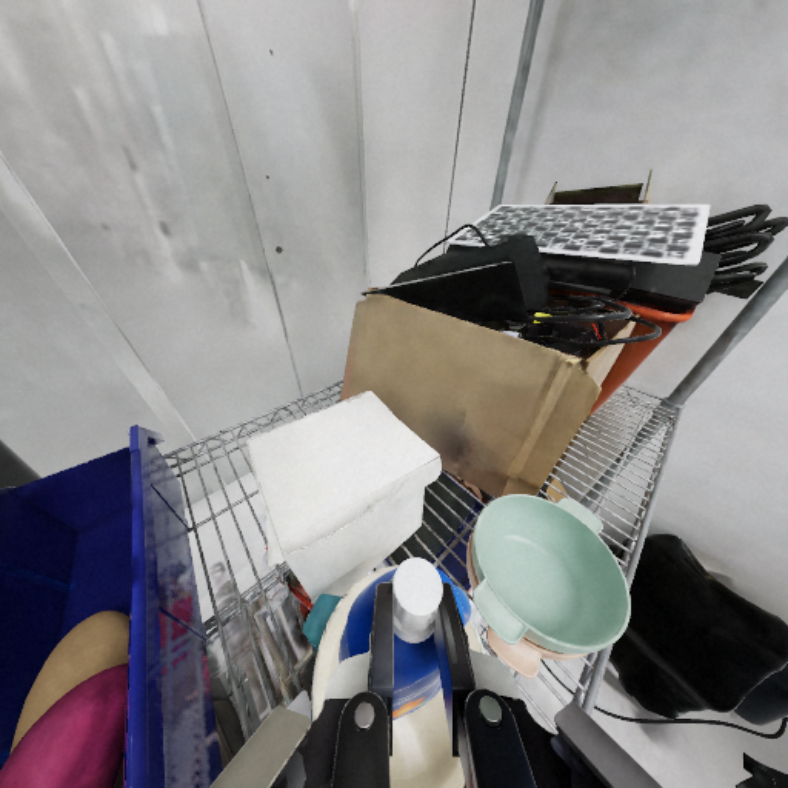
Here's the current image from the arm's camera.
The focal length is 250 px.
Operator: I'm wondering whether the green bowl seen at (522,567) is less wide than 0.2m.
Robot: yes
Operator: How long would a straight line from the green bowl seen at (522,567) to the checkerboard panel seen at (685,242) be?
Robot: roughly 0.407m
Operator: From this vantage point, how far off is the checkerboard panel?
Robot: roughly 0.286m
